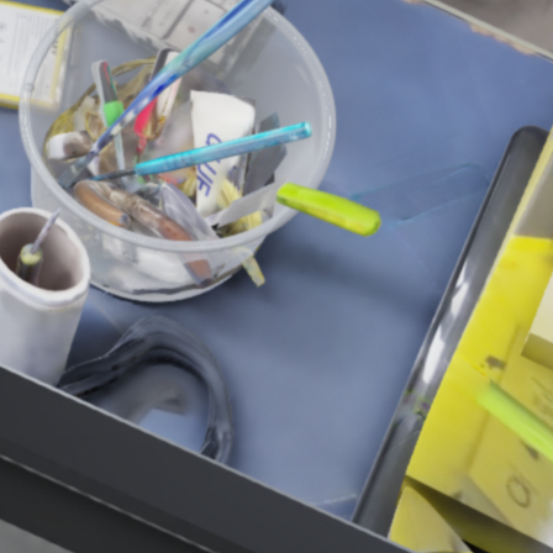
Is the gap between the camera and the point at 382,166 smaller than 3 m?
Yes
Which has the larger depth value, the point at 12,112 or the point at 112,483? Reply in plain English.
The point at 12,112 is further away.
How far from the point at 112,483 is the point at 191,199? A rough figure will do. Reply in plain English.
Close to 0.6 m.
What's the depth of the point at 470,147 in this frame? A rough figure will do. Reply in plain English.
Roughly 1.7 m.
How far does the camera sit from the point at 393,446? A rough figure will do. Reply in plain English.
Roughly 1.6 m.
